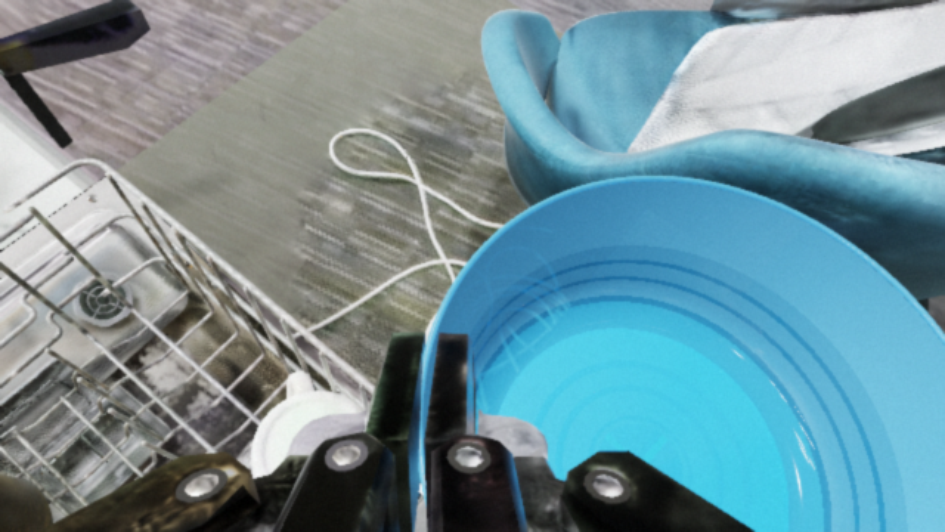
What about the dishwasher wire rack at (225, 265), within 70 cm of the jaw tips? True or false?
=> True
